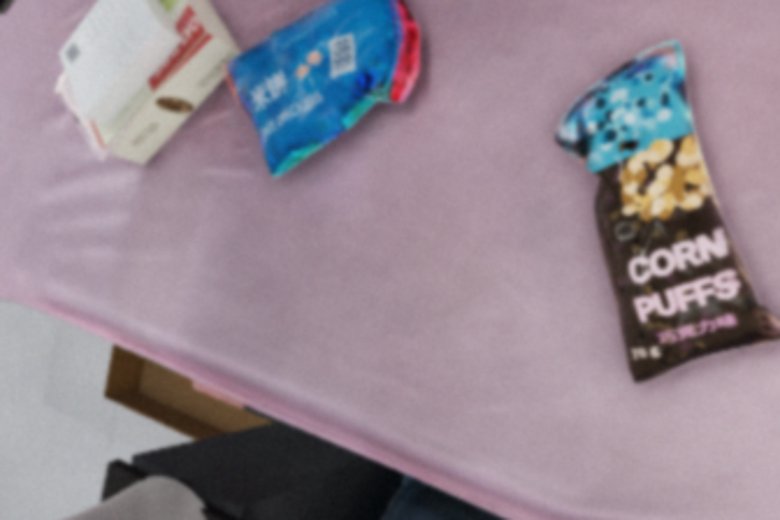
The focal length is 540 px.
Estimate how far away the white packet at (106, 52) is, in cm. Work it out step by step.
Real size ≈ 8.3 cm
Edge pixels: (74, 31), (152, 83)
Apparent size = √((152 − 74)² + (83 − 31)²) = 94 px
Depth = focal length × real size ÷ apparent size = 540 × 8.3 ÷ 94 = 47.7 cm
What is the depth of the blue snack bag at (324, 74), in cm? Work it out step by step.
Real size ≈ 15.6 cm
Edge pixels: (248, 120), (415, 20)
Apparent size = √((415 − 248)² + (120 − 20)²) = 195 px
Depth = focal length × real size ÷ apparent size = 540 × 15.6 ÷ 195 = 43.2 cm
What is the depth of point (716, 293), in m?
0.31
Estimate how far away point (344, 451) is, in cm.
67.3
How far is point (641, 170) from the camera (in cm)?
32.0
